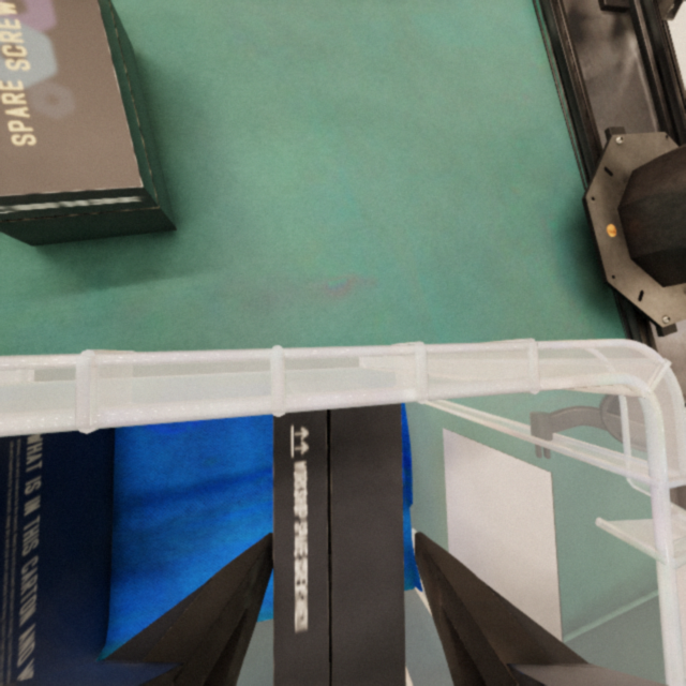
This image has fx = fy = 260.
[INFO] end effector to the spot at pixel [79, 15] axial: 23 millimetres.
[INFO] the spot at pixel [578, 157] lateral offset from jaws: Right: 265 millimetres.
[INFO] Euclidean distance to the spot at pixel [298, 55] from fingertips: 364 millimetres.
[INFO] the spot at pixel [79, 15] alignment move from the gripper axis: Left: 144 millimetres / up: 273 millimetres.
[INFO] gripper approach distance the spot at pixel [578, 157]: 170 millimetres.
